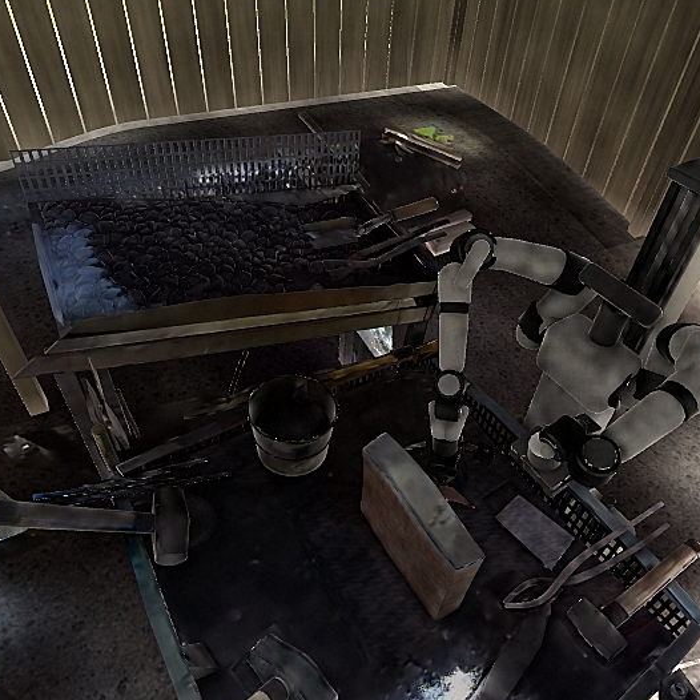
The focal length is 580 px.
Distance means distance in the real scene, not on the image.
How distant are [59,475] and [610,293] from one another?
1.760 meters

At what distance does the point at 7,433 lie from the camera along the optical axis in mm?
2040

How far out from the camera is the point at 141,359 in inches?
50.03

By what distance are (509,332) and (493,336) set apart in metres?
0.083

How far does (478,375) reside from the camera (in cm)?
234.7

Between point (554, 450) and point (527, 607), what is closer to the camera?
point (554, 450)

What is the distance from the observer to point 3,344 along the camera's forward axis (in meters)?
1.880

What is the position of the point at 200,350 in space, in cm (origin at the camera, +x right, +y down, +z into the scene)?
(-33.7, 0.2, 132.5)

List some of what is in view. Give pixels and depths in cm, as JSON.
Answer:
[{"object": "large rectangular block", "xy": [423, 542], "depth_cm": 106.8}, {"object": "metal bucket", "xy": [284, 431], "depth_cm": 135.1}, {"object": "small dark grey block", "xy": [196, 654], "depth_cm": 106.0}, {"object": "sledgehammer", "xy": [20, 514], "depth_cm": 106.5}, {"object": "club hammer", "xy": [594, 634], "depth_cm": 111.0}]

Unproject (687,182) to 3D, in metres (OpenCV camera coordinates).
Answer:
(0.597, -0.295, 1.016)

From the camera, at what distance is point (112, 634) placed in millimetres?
1584

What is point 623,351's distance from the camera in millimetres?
1184

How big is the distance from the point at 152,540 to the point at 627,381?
40.29 inches

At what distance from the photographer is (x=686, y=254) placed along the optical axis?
107.9 cm

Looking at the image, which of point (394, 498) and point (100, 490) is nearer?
point (394, 498)

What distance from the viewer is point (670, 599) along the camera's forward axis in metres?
1.145

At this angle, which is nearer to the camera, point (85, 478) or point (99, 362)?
point (99, 362)

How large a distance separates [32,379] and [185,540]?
115.0 cm
